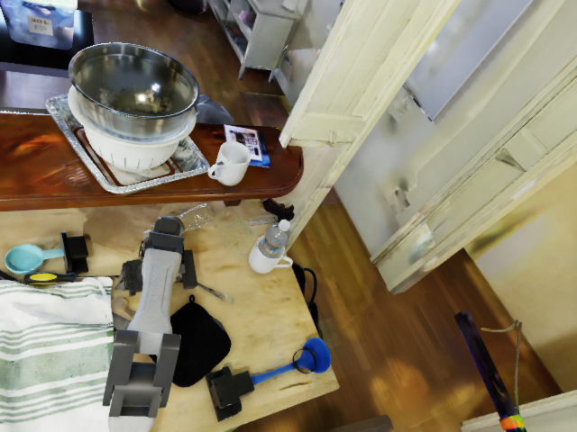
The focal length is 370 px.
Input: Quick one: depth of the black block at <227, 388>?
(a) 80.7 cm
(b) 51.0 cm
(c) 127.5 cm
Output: (a) 80.7 cm
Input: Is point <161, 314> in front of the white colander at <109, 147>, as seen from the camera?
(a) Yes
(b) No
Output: (a) Yes
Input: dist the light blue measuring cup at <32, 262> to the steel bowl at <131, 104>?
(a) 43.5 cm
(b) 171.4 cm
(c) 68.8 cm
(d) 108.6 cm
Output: (a) 43.5 cm
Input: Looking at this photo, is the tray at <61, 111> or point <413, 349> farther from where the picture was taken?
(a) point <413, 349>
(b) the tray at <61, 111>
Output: (a) point <413, 349>
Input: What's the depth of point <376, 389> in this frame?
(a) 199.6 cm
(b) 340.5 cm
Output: (a) 199.6 cm
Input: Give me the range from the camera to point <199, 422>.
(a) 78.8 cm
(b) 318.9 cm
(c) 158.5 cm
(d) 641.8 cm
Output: (a) 78.8 cm
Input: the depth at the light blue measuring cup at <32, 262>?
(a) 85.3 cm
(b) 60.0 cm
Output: (a) 85.3 cm
